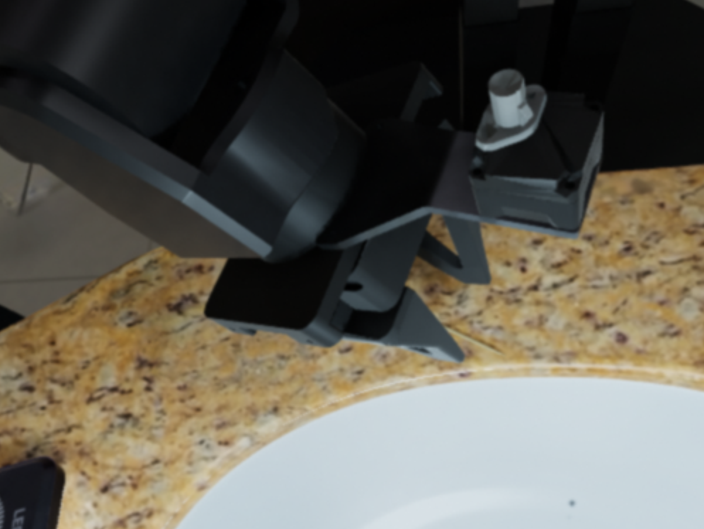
Estimate how far from the lens pixel (214,308) is. [inches] Return JSON. -> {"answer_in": 9.0}
depth from camera for pixel (492,4)
[inches] Return JSON. -> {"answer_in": 22.1}
Which sits further from the lens, pixel (149,3) or pixel (536,9)? Return JSON. -> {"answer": "pixel (536,9)"}
How long would a straight line from pixel (492,4) to pixel (149,3) be, in inches? Return JSON. -> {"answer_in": 18.4}
I'm checking: pixel (463,206) further than 3.4 in from the camera? Return JSON. -> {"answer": true}
camera to pixel (302,155) distance pls
[inches] Return JSON. -> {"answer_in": 7.1}
